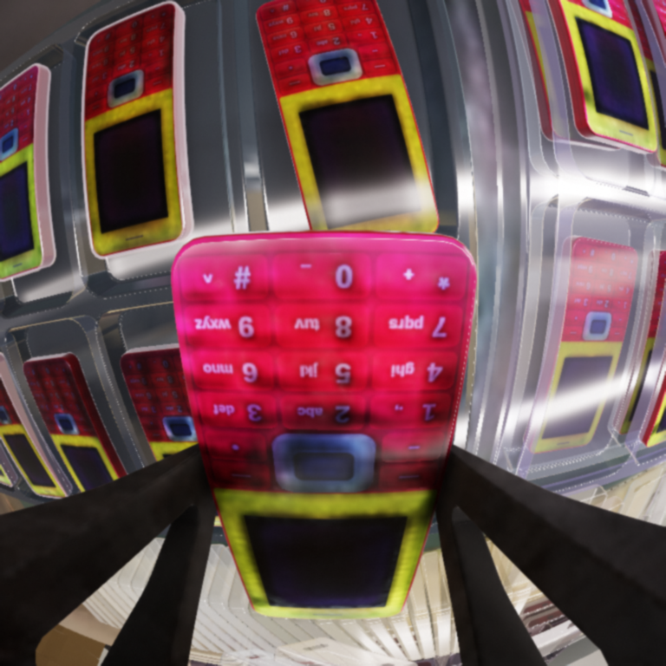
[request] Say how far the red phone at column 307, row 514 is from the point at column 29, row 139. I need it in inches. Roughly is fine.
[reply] 8 in
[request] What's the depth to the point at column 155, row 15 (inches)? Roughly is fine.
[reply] The point at column 155, row 15 sits about 4 in away.
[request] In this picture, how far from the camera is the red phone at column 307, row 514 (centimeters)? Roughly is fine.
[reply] The red phone at column 307, row 514 sits about 7 cm away.
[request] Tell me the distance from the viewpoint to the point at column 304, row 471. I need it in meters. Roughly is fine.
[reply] I'd say 0.06 m.
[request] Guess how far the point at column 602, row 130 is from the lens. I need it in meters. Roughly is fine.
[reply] Roughly 0.09 m from the viewpoint.
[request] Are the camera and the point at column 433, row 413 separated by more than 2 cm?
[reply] Yes
